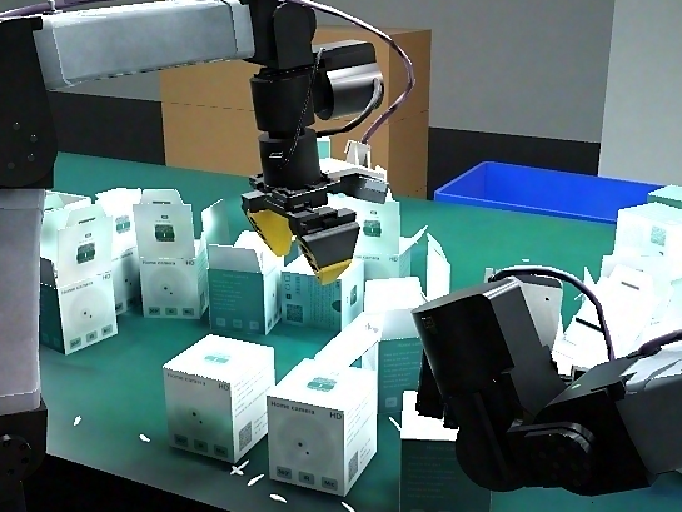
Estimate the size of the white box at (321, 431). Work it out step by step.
Physical size ≈ 13.4 cm
Edges: (321, 362), (321, 490)
Size in pixels = 490 − 362 = 128 px
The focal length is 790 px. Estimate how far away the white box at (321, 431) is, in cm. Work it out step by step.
Distance = focal length × physical size ÷ size in pixels = 790 × 13.4 ÷ 128 = 82.7 cm
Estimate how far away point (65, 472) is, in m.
0.86
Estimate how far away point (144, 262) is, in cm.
118.3
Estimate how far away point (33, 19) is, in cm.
58.9
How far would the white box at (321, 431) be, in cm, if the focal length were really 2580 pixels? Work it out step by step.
Distance = focal length × physical size ÷ size in pixels = 2580 × 13.4 ÷ 128 = 270.1 cm
